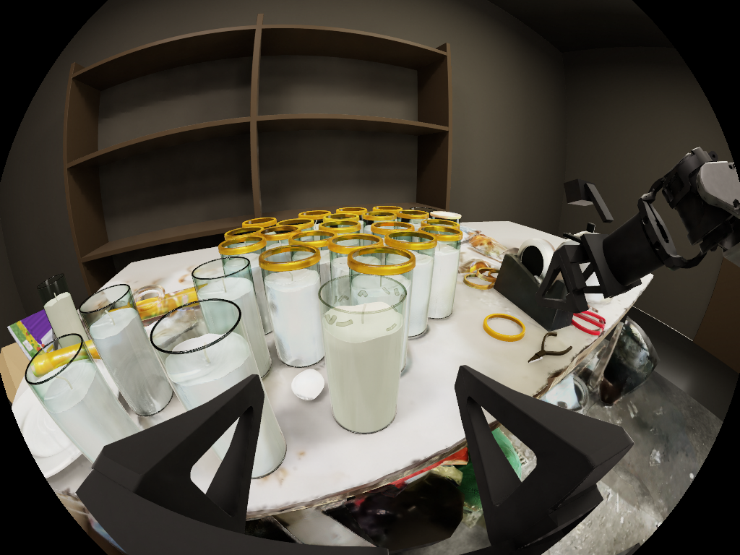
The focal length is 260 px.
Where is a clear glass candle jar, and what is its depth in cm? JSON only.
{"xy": [372, 320], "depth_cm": 17.6}
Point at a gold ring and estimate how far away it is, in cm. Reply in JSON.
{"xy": [490, 332], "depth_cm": 37.8}
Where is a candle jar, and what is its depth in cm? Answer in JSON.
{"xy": [298, 269], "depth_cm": 27.0}
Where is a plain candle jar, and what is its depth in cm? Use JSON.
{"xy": [76, 322], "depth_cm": 26.0}
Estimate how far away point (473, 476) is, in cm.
59.2
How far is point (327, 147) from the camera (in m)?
1.432
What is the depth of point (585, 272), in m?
0.272
